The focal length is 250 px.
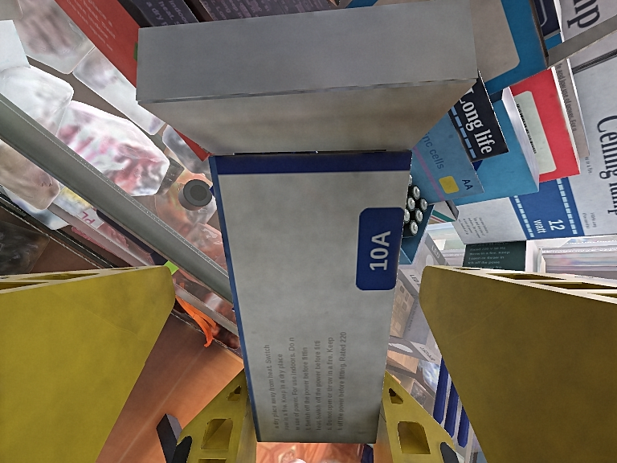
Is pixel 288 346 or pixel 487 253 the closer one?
pixel 288 346

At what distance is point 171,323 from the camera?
0.85m

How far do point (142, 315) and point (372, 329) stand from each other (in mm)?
76

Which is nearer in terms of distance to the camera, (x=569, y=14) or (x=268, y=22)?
(x=268, y=22)

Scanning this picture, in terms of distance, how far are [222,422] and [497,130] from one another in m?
0.23

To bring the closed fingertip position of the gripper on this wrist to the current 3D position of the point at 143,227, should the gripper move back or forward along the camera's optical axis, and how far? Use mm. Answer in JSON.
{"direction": "forward", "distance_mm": 49}

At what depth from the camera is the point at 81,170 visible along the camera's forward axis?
12.4 cm

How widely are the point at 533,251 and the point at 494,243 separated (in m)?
0.05

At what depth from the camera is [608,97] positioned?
196 mm

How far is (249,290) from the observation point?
8.9cm

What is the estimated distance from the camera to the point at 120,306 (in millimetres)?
64

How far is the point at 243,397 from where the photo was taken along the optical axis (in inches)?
4.43

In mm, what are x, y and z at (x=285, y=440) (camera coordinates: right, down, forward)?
(-11, 101, 123)

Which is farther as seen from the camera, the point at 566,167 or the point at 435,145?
the point at 566,167

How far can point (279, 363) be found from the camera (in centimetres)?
10.2

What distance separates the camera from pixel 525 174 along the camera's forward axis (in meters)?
0.19

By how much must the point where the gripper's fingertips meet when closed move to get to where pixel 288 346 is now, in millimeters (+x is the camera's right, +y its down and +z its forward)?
(-4, 27, 11)

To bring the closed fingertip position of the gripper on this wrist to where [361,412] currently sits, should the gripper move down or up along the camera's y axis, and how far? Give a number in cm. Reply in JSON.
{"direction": "down", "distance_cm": 6.3}

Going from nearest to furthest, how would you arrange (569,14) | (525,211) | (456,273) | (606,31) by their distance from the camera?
1. (456,273)
2. (606,31)
3. (569,14)
4. (525,211)

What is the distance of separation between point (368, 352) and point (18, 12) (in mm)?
205

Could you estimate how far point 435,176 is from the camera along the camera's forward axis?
20.0cm

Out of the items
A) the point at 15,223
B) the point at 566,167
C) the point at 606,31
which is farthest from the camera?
the point at 15,223

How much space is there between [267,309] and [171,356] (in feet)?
3.10

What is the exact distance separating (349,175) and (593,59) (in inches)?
9.90

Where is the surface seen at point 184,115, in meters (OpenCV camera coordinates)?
(-0.024, -0.023, 0.049)

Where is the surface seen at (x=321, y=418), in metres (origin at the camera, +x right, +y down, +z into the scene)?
(0.006, 0.085, 0.115)

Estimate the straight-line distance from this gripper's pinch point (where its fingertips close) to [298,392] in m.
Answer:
0.06
